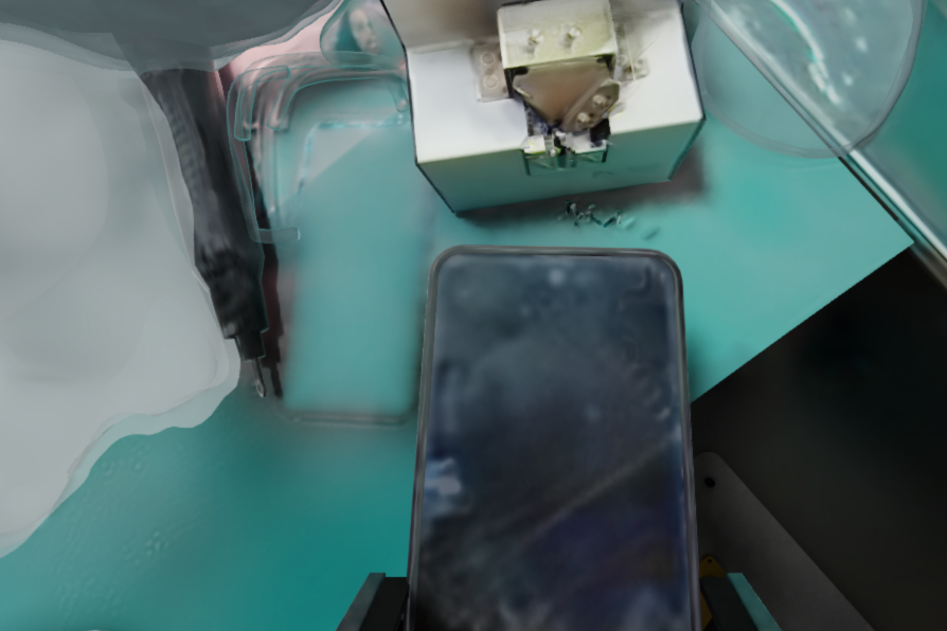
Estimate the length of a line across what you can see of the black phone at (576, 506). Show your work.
Actual size ≈ 7.9 cm
Edge pixels: (412, 506), (695, 506)
Apparent size = 695 - 412 = 283 px
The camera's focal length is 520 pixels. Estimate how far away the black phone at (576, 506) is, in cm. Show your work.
Distance from the camera = focal length * actual size / apparent size = 520 * 7.9 / 283 = 14.5 cm
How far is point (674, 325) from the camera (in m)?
0.16
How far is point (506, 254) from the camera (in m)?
0.16
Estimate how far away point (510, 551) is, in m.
0.14
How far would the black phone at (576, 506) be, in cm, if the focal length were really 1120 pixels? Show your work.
Distance from the camera = focal length * actual size / apparent size = 1120 * 7.9 / 283 = 31.3 cm
